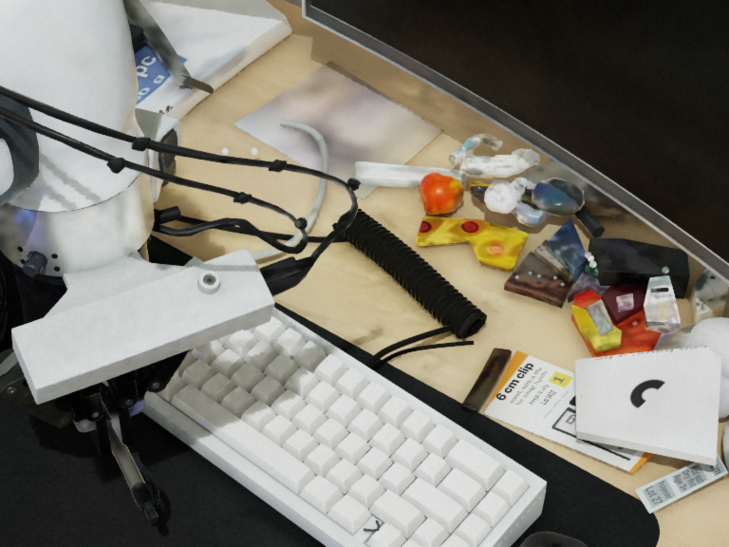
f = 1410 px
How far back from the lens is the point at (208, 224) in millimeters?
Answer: 804 mm
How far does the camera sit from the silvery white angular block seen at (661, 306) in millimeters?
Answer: 1043 mm
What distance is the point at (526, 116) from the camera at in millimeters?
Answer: 1056 mm
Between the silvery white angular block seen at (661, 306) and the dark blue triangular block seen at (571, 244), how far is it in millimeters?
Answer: 91 mm
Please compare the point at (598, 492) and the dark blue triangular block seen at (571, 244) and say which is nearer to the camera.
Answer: The point at (598, 492)
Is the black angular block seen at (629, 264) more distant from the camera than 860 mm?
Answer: Yes
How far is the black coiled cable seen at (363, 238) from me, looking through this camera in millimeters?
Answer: 1098 mm
